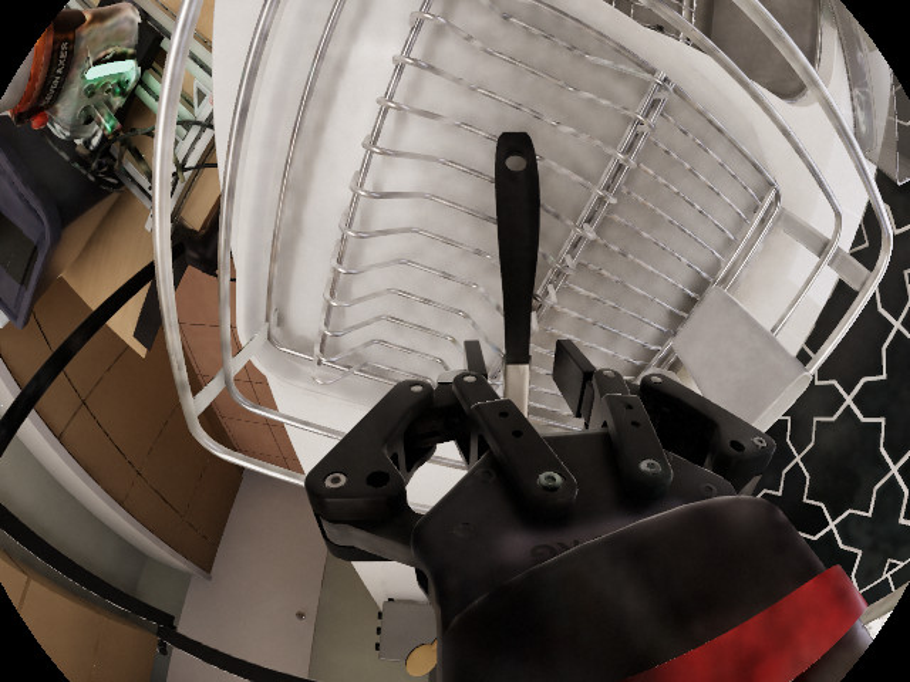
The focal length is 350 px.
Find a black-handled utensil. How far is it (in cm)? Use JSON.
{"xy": [523, 236], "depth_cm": 17.7}
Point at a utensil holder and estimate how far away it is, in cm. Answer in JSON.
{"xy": [774, 380], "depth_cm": 15.3}
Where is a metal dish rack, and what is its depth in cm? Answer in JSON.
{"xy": [168, 101], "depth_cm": 7.4}
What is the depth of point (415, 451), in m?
0.119
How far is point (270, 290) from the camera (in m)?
0.236
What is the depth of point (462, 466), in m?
0.264
